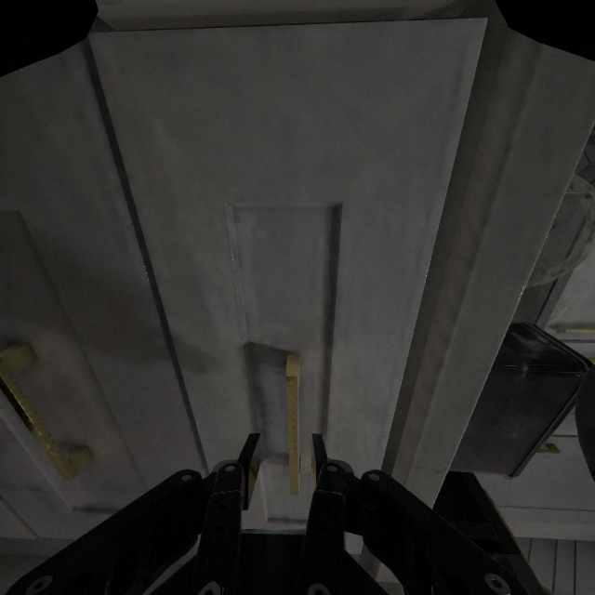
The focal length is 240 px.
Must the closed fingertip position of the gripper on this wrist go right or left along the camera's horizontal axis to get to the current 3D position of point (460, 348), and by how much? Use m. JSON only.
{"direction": "right", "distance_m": 0.123}

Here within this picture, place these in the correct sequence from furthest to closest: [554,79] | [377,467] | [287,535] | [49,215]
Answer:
[377,467], [49,215], [554,79], [287,535]

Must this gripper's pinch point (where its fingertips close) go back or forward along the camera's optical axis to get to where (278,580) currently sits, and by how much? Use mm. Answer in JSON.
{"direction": "back", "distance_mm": 90}

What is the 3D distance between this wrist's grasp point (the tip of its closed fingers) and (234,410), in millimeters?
74

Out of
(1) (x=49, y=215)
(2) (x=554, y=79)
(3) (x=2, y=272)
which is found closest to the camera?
(2) (x=554, y=79)

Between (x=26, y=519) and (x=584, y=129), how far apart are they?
0.66 meters

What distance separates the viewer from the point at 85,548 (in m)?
0.07

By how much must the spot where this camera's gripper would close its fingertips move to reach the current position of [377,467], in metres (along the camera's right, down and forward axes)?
(0.088, 0.071, 0.082)

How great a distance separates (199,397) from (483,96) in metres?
0.29

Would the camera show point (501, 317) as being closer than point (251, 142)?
No

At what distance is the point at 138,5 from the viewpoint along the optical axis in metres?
0.11

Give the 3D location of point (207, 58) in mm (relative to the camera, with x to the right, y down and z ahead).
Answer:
(-42, -112, 111)

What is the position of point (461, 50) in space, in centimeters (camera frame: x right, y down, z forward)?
(7.4, -11.1, 10.6)

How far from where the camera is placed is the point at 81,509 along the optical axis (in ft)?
1.00

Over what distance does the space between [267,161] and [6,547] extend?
27.20 inches

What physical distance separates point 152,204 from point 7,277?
13.8 cm

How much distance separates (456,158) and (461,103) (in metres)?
0.04

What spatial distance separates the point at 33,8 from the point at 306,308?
16.1 cm

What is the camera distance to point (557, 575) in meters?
0.78

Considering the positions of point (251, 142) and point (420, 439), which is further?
point (420, 439)

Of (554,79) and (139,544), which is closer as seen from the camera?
(139,544)

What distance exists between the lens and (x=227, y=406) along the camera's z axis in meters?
0.21

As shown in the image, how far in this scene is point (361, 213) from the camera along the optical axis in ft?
0.45

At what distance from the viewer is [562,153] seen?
0.12 m

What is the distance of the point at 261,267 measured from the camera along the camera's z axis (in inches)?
6.20

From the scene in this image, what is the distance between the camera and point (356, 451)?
0.747 ft

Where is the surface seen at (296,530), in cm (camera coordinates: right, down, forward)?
(0.0, 8.1, 8.2)
